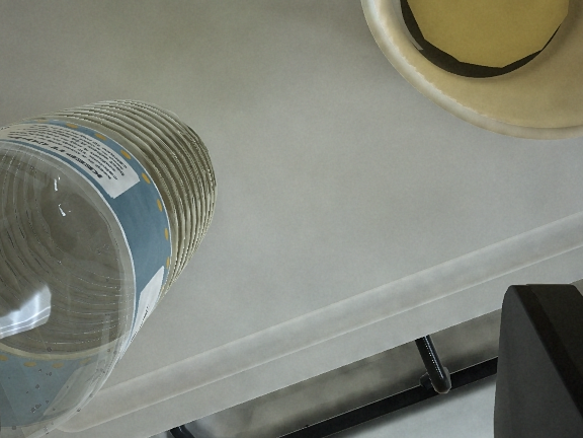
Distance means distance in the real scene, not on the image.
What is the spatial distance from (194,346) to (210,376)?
1.3 cm

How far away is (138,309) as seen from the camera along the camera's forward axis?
20.5 centimetres

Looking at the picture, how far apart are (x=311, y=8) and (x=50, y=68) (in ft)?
0.31

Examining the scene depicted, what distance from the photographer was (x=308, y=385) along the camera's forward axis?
41.2cm

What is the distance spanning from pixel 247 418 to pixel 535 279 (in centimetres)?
14.9

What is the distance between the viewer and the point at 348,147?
0.33 m

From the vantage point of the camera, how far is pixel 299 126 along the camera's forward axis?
33.1cm

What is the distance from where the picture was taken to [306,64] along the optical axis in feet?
1.07

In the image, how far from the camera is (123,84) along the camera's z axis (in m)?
0.33

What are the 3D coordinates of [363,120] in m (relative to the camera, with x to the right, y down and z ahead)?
(0.026, -0.035, 0.329)

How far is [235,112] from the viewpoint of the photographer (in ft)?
1.09

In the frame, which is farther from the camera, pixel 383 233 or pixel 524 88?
pixel 383 233

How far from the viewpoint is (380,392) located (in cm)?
39.8

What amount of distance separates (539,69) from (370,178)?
71 mm

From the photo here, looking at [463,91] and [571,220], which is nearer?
[463,91]

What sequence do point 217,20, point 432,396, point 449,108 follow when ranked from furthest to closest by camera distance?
point 432,396 > point 217,20 > point 449,108

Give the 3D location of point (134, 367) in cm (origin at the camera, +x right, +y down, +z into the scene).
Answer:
(-5.9, 5.6, 34.9)

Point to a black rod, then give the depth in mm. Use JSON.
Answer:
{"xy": [438, 374], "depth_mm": 357}
